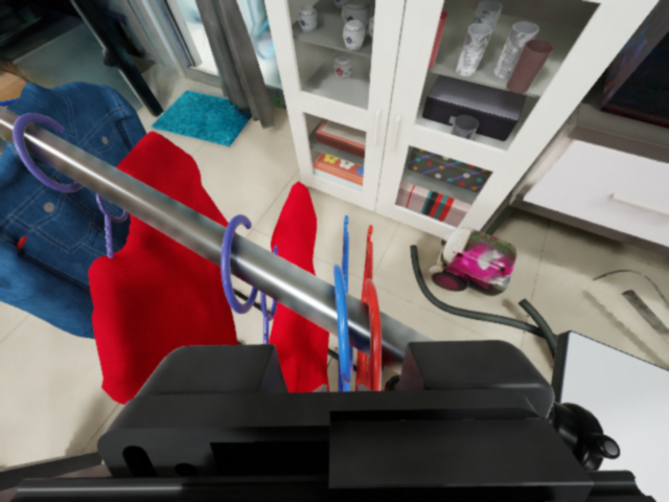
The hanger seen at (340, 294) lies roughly 0.06 m from the fingertips.
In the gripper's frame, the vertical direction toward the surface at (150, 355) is down.
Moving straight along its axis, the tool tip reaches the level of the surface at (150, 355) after 0.12 m.
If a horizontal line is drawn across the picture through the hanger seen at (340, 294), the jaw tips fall below it.
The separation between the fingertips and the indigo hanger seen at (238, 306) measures 0.08 m.
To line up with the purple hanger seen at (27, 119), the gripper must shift left.
